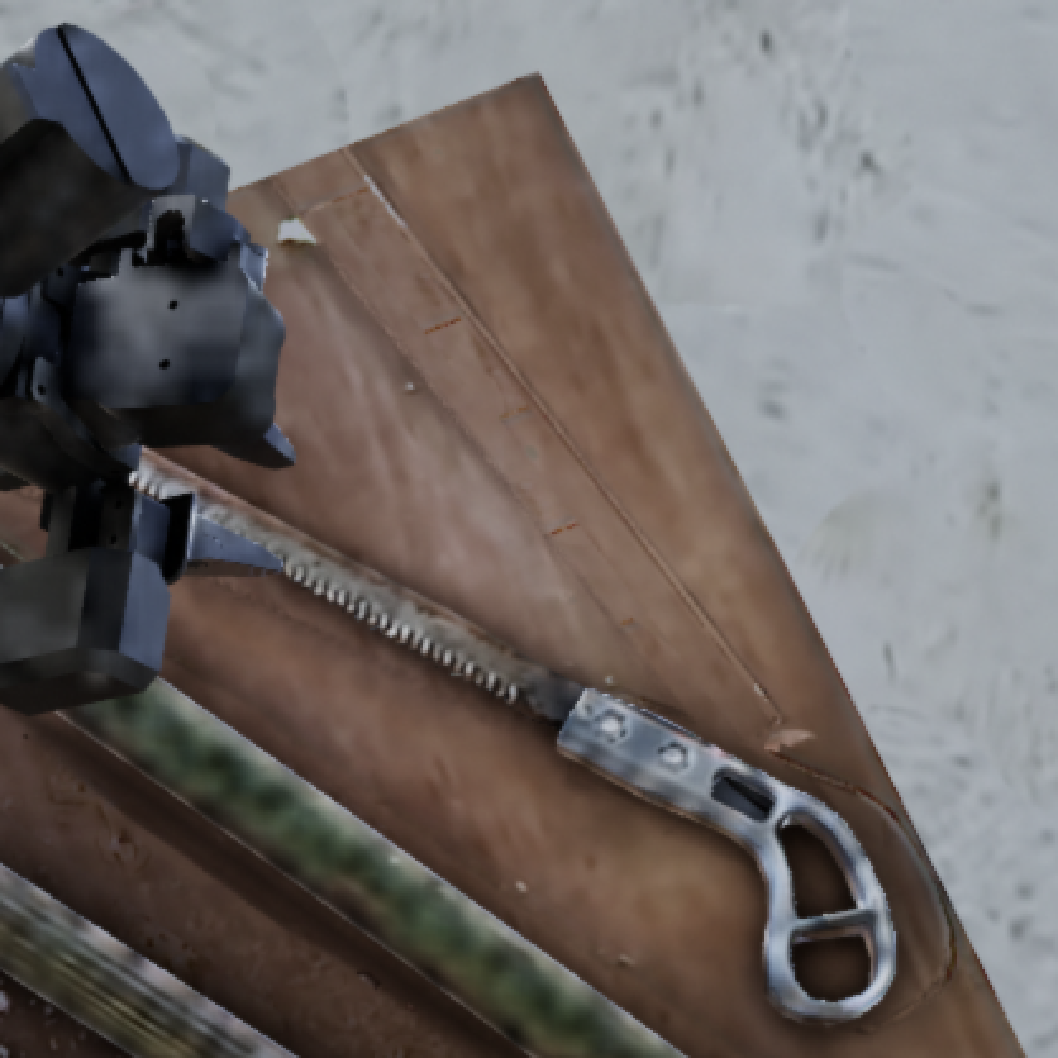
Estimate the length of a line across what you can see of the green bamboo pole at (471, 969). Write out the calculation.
Actual size ~ 3.0 cm
Endpoints: (452, 997), (505, 924)
Apparent size = sqrt((505 - 452)**2 + (997 - 924)**2) = 90 px
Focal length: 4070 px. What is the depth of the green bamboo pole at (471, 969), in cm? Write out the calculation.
Depth = focal length * actual size / apparent size = 4070 * 3.0 / 90 = 135.7 cm
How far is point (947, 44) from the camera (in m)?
2.396
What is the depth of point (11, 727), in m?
1.378
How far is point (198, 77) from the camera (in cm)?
233.3
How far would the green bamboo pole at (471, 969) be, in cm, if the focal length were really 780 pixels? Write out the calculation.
Depth = focal length * actual size / apparent size = 780 * 3.0 / 90 = 26.0 cm
